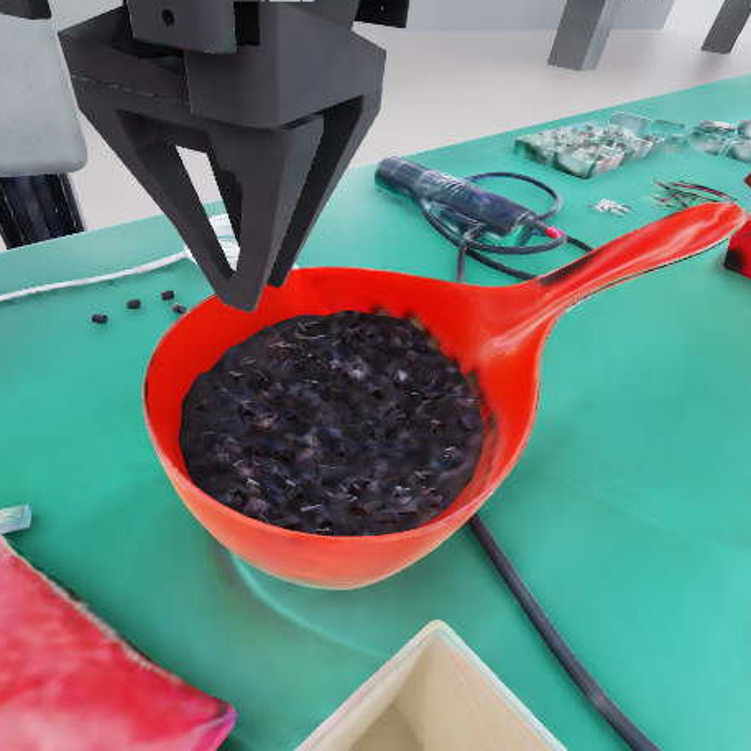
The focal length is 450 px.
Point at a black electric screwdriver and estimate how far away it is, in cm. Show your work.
Location: (441, 188)
Endpoints: (456, 232), (476, 185)
Span in pixels = sqrt((476 - 456)**2 + (232 - 185)**2) = 51 px
Physical span ~ 5.4 cm
Depth = focal length * physical span / span in pixels = 450 * 5.4 / 51 = 47.6 cm
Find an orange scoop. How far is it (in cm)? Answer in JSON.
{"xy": [523, 316], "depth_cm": 22.7}
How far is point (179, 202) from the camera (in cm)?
14.4
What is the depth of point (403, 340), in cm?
24.8
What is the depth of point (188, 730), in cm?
14.4
